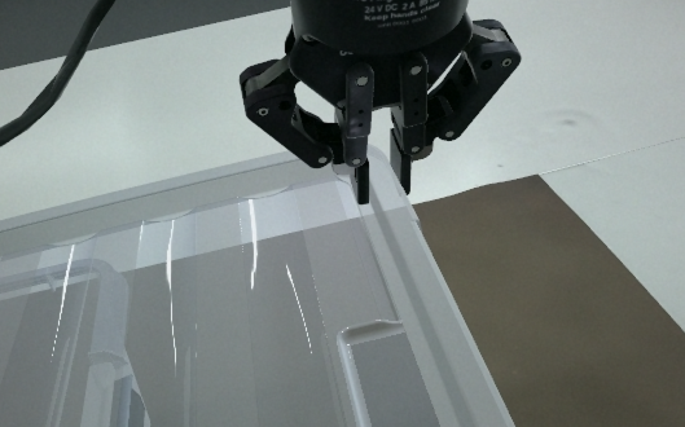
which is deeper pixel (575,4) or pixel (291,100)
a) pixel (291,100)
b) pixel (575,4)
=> b) pixel (575,4)
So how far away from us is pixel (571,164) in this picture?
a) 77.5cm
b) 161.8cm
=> a) 77.5cm
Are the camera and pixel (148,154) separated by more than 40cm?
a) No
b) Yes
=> b) Yes
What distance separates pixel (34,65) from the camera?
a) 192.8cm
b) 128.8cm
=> b) 128.8cm
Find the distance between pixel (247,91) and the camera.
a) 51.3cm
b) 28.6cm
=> b) 28.6cm
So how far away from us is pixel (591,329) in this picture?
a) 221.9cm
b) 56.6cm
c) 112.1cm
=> b) 56.6cm
